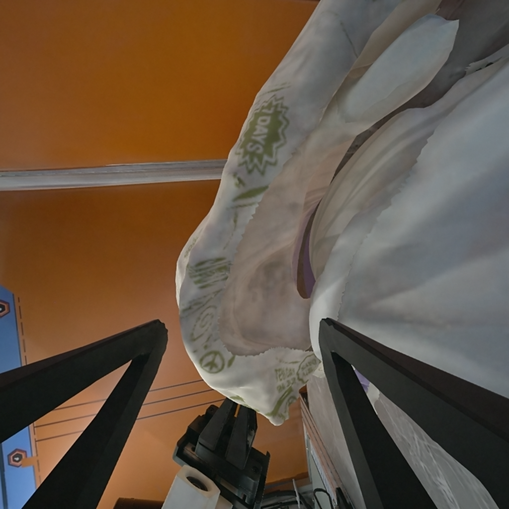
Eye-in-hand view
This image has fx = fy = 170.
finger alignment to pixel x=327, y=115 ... 1.5in right / 3.8in up.
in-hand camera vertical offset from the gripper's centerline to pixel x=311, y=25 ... 5.5in up.
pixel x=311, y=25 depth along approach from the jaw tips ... 1.4in.
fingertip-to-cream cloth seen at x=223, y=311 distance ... 1.2in.
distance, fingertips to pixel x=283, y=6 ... 14.2in.
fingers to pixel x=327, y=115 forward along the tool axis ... 0.8in.
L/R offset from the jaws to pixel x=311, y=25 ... 1.3in right.
